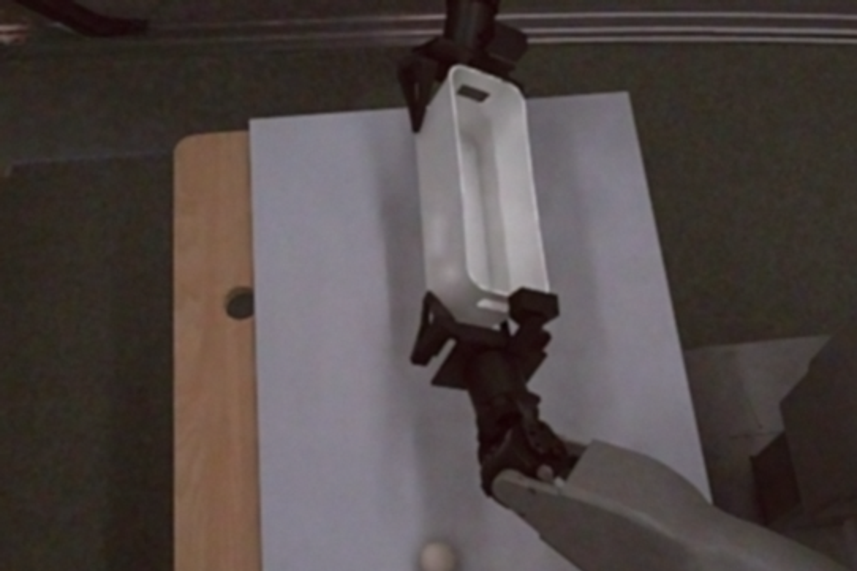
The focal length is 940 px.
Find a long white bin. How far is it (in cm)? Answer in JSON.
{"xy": [473, 181], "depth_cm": 108.4}
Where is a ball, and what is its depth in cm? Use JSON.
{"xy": [430, 557], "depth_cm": 97.7}
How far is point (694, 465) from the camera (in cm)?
106.6
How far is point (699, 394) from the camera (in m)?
1.486
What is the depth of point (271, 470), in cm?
104.4
